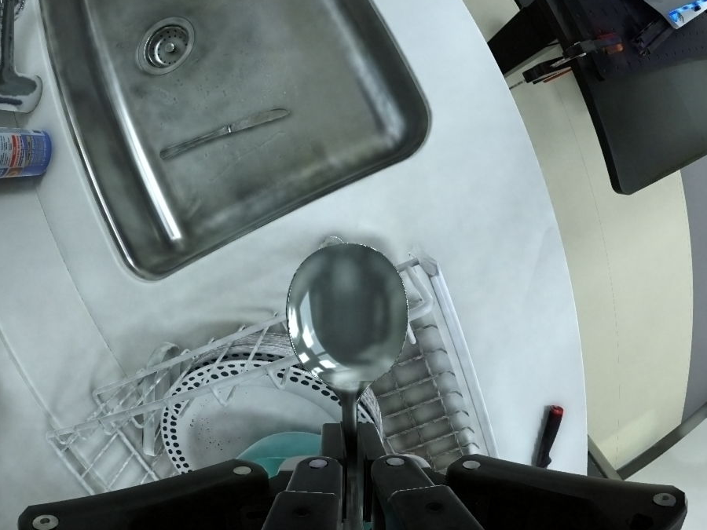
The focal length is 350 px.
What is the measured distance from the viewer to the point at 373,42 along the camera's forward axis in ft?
1.319

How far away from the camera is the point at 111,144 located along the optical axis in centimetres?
42.8

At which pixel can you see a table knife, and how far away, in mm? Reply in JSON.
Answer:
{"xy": [164, 155], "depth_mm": 486}

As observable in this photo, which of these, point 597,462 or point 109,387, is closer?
point 109,387

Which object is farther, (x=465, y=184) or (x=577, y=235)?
(x=577, y=235)

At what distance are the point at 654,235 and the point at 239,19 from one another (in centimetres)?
178.9

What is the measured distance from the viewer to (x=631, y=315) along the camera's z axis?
1319 millimetres

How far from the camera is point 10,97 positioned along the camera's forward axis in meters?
0.273

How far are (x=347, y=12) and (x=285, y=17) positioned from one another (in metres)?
0.099

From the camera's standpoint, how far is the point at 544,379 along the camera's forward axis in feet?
1.402

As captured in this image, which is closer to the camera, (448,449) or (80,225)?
(80,225)

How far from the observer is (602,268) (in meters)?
1.267

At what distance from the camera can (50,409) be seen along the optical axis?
274 millimetres

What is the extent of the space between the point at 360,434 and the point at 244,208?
45.5 centimetres

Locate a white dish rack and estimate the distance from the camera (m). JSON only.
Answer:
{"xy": [431, 276], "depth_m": 0.252}

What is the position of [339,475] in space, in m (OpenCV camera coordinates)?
(-0.003, 0.049, 0.071)

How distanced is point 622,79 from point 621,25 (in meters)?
0.080

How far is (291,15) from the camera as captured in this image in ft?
1.436

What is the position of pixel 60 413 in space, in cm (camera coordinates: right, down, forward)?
(-34.4, 17.3, 28.6)
